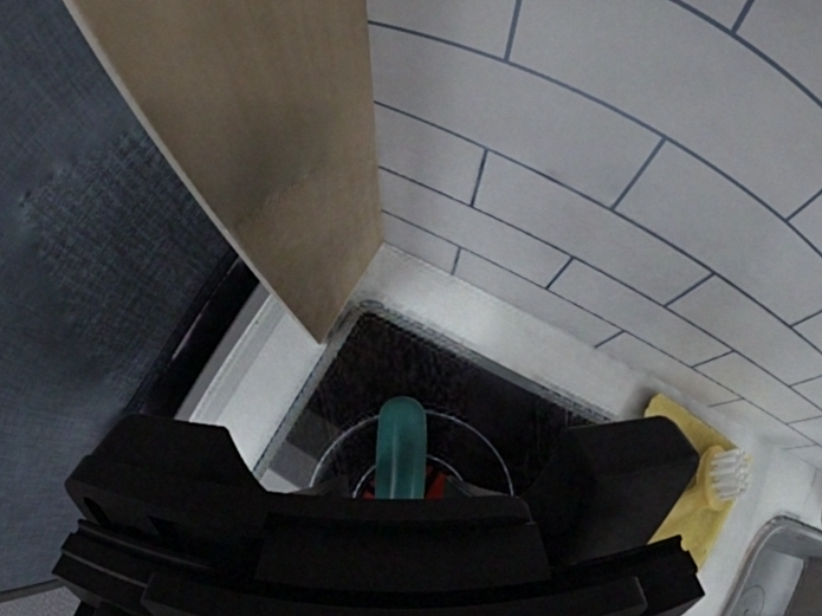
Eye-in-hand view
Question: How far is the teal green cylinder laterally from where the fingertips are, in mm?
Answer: Left: 1 millimetre.

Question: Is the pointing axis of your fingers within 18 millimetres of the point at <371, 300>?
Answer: No.

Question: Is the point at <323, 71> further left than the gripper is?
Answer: Yes.

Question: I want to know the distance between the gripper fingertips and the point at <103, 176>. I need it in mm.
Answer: 206 millimetres.

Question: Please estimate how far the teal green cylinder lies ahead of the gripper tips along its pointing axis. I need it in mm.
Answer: 29 millimetres.

